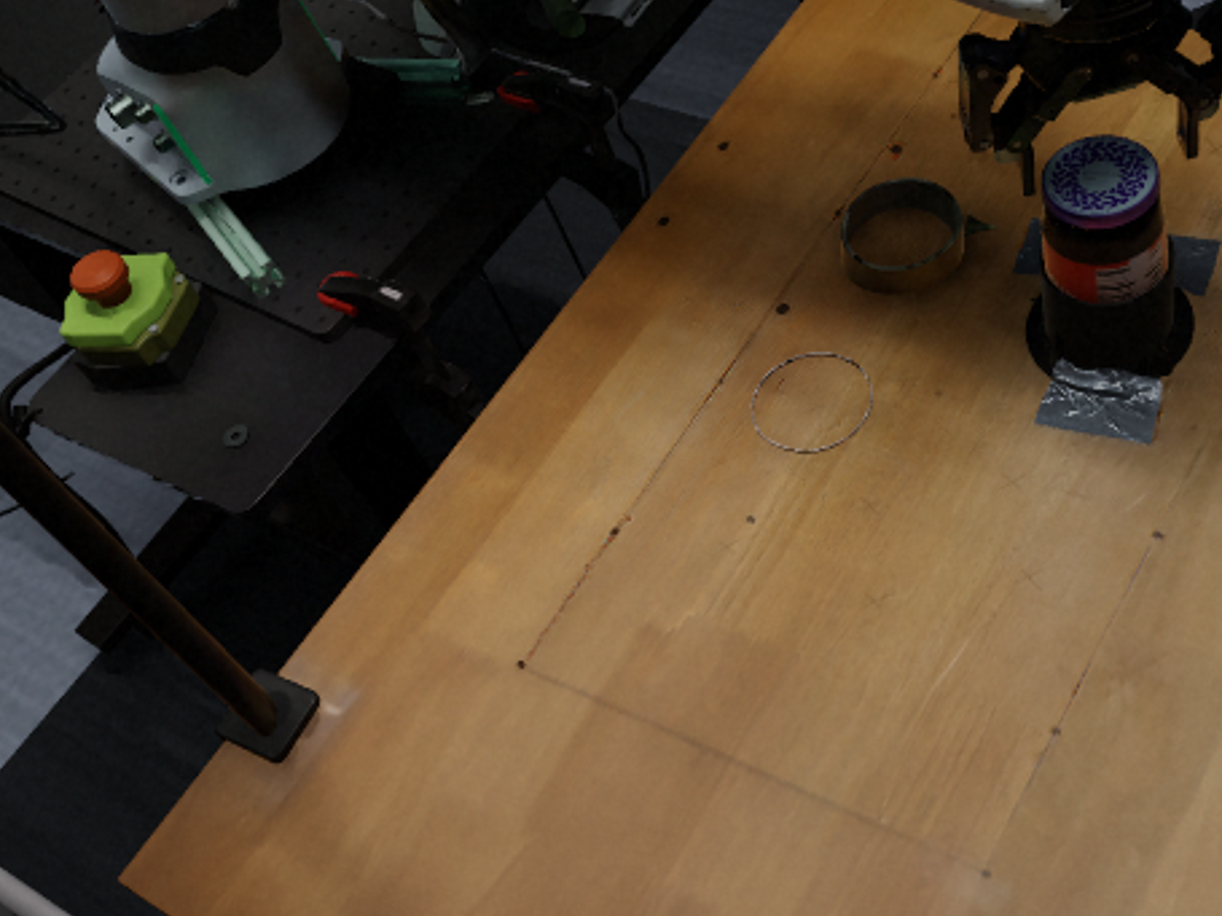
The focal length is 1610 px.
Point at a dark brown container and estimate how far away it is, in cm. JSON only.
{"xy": [1105, 251], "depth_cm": 91.0}
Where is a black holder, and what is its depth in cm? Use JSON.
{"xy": [1097, 393], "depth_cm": 98.4}
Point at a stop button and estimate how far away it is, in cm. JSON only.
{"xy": [143, 342], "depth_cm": 116.4}
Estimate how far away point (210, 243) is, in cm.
126.5
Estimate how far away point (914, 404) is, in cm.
101.3
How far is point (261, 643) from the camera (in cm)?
210.3
